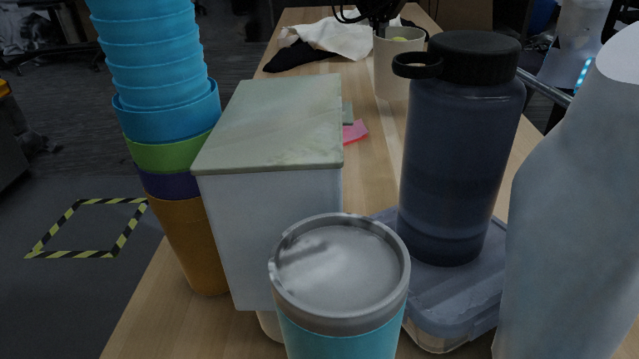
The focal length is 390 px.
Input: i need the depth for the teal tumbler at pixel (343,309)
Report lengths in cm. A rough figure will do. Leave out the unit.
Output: 20
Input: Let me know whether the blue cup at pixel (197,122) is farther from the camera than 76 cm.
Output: no
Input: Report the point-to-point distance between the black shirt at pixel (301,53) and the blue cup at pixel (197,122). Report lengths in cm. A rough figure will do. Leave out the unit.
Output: 82
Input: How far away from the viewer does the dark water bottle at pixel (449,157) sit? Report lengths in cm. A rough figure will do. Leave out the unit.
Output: 30
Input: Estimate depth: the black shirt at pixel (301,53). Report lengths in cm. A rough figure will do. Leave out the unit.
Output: 108
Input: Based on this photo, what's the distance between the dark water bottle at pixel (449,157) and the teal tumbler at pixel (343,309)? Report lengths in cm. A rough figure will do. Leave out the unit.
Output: 16
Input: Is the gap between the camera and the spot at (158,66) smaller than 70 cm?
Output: yes
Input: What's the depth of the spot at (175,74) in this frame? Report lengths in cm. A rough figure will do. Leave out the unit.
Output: 30
